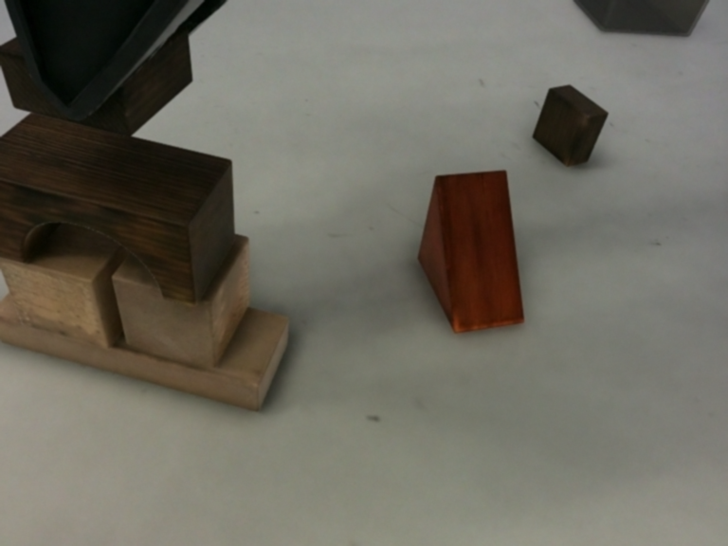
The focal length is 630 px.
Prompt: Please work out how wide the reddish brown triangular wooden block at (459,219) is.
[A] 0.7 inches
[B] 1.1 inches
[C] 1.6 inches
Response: [C] 1.6 inches

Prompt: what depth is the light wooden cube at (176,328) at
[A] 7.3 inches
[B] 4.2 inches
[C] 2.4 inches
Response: [A] 7.3 inches

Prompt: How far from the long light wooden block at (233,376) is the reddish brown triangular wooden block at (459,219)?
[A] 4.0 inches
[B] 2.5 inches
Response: [A] 4.0 inches

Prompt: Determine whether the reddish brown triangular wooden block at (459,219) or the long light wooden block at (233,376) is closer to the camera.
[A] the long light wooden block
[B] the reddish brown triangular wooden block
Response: [A] the long light wooden block

